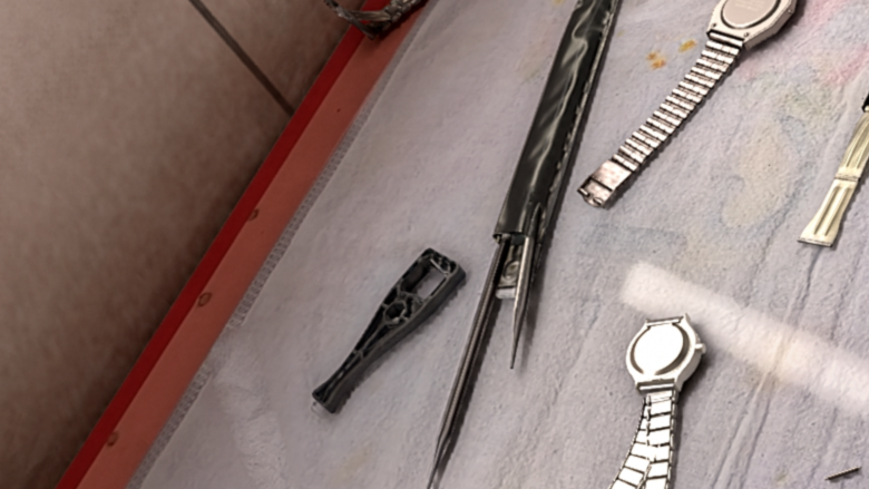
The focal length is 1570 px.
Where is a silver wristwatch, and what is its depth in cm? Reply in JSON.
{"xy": [729, 25], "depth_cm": 64.5}
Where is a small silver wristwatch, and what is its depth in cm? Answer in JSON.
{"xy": [679, 357], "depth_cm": 53.6}
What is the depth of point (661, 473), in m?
0.51
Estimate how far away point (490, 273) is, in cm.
61.3
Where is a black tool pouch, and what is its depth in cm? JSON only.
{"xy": [592, 19], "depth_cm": 69.1}
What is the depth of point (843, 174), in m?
0.57
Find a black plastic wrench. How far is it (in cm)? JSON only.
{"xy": [384, 335], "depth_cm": 61.4}
